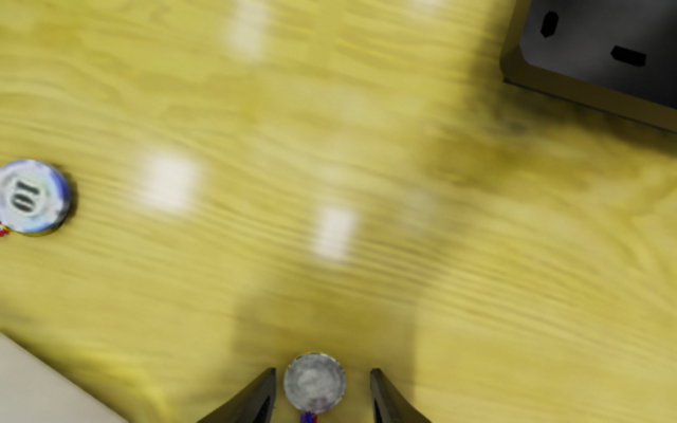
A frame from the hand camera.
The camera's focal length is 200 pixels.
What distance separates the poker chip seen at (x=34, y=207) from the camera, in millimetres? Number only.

107

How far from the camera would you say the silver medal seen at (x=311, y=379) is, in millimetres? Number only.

116

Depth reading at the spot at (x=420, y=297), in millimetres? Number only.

117

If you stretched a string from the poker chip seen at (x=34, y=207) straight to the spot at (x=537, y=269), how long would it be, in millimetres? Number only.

286

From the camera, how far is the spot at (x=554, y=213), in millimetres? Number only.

116

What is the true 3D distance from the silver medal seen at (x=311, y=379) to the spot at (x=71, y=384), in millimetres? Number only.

139

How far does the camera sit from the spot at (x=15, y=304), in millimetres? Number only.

116

